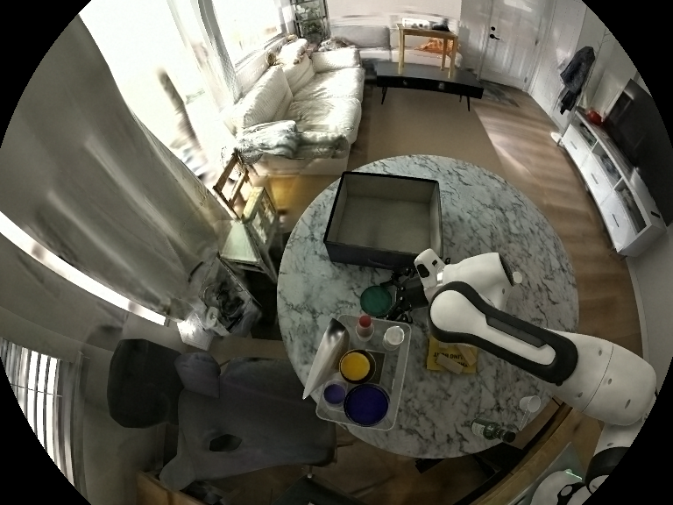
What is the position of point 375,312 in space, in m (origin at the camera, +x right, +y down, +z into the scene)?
(0.103, 0.159, 0.625)

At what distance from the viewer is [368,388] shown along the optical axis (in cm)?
42.8

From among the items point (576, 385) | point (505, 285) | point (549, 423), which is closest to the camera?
point (576, 385)

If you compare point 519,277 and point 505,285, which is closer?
point 505,285

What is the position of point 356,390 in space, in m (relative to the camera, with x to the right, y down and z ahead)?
(0.039, 0.274, 0.427)

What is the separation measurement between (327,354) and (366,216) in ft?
1.664

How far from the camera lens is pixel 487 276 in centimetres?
37.3

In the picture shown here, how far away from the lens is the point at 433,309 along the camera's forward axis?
1.139 ft

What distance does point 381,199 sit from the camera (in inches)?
31.67

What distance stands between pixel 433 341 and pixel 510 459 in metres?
0.573

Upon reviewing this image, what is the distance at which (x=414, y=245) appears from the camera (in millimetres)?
709

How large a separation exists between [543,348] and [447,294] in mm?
169

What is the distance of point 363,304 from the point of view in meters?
0.640

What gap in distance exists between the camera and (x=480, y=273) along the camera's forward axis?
0.384m

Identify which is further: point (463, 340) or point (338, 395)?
point (338, 395)

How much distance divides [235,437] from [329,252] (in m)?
0.805

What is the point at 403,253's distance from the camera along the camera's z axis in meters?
0.578
